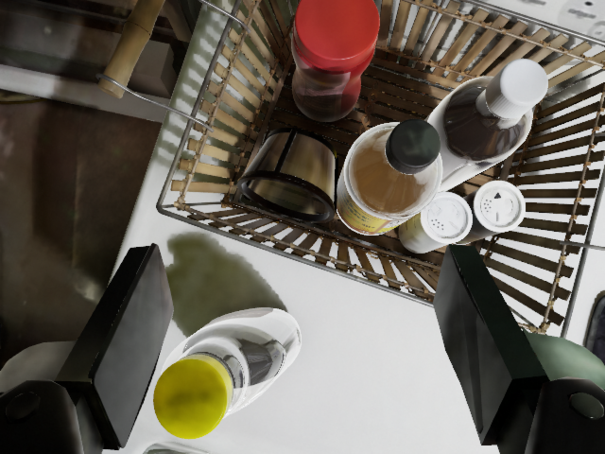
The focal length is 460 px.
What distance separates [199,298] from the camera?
0.449 m

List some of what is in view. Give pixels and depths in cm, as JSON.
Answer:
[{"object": "coffee filter", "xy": [277, 184], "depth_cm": 44.7}, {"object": "basket", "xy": [129, 55], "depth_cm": 34.6}, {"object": "vinegar bottle", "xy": [368, 185], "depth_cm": 30.6}]

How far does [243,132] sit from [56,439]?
38.8 centimetres

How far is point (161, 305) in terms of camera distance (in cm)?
10.6

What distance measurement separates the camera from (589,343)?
0.439 meters

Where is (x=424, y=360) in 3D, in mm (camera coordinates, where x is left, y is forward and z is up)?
(-117, 443, -128)

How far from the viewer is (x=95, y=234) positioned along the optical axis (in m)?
1.371

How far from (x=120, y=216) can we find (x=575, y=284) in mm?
1275

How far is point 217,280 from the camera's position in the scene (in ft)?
1.481

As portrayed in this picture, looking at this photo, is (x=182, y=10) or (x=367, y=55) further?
(x=182, y=10)

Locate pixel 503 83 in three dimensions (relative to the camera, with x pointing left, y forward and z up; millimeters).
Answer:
(-117, 270, 84)

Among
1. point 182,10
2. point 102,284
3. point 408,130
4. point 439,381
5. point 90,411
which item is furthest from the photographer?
point 102,284

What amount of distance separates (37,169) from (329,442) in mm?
1326

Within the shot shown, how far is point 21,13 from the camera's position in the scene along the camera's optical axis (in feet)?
4.235

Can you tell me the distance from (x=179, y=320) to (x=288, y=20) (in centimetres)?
32.1

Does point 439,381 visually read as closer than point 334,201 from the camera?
No

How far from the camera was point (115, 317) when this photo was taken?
0.275ft

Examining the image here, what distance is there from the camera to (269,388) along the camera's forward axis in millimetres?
440
